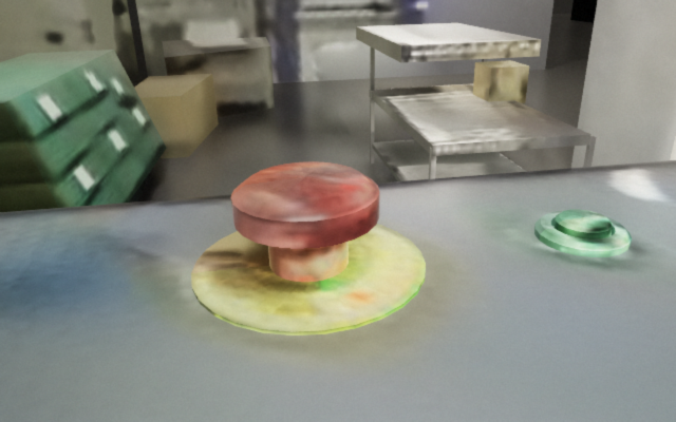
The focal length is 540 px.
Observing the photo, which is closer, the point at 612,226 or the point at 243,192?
the point at 243,192

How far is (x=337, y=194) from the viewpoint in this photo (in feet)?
0.43

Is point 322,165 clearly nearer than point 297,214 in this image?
No

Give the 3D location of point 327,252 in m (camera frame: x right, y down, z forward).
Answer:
(-0.003, 0.011, 0.138)

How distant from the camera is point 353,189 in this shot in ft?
0.44

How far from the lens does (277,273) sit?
0.14 m

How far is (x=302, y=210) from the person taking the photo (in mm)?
125

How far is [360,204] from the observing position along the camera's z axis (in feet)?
0.43

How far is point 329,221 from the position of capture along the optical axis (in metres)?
0.12

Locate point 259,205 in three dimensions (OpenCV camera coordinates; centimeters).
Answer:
(-1.9, -0.1, 12.9)

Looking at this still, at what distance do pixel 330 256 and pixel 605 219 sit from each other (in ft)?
0.28

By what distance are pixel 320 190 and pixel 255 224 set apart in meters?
0.02

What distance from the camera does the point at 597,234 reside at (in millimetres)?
154

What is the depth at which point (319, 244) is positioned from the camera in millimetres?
127
